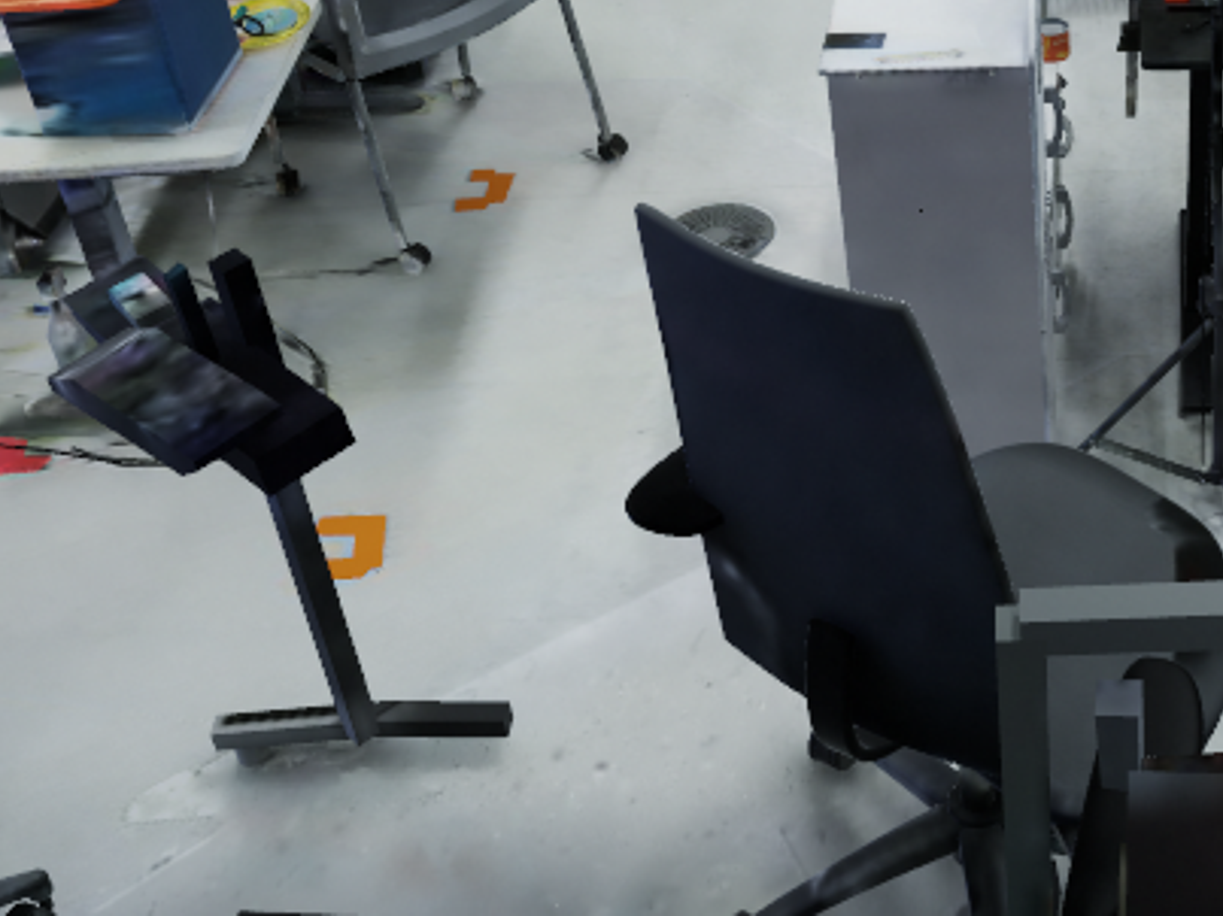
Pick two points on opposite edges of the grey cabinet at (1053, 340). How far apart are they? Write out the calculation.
True size ≈ 27.7 cm
Opposite edges: (1043, 431), (1062, 268)
Size in pixels = sqrt((1062 - 1043)^2 + (431 - 268)^2) = 164 px
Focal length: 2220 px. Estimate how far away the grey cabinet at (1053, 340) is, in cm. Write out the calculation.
Distance from the camera = focal length * true size / size in pixels = 2220 * 27.7 / 164 = 375.0 cm
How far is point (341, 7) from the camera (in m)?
4.079
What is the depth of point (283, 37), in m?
3.934
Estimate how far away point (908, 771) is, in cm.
298.3
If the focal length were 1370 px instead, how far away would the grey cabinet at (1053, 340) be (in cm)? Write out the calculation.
Distance from the camera = focal length * true size / size in pixels = 1370 * 27.7 / 164 = 231.4 cm
